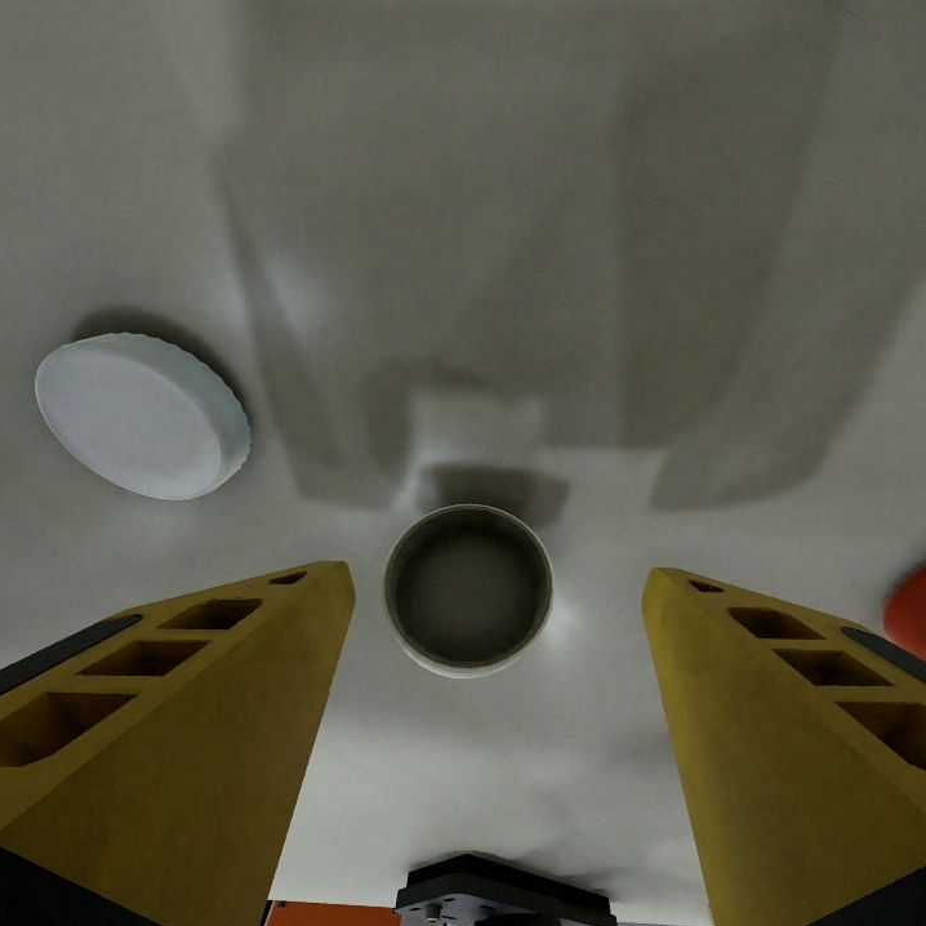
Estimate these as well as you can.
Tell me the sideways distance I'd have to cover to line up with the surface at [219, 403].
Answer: Approximately 61 millimetres to the left.
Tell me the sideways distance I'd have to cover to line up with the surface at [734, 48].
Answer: Approximately 38 millimetres to the right.
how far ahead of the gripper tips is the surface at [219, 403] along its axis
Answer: I'd say 14 millimetres.
